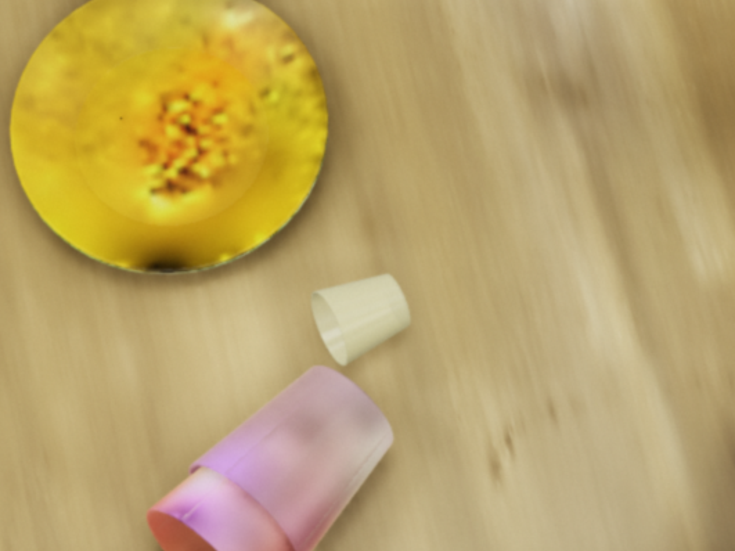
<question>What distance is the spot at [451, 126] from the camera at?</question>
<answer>1.79 m</answer>
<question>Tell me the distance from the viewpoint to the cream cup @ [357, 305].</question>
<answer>1.71 m</answer>
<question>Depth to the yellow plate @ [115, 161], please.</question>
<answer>1.78 m</answer>
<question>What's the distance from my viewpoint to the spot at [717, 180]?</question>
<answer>1.78 m</answer>
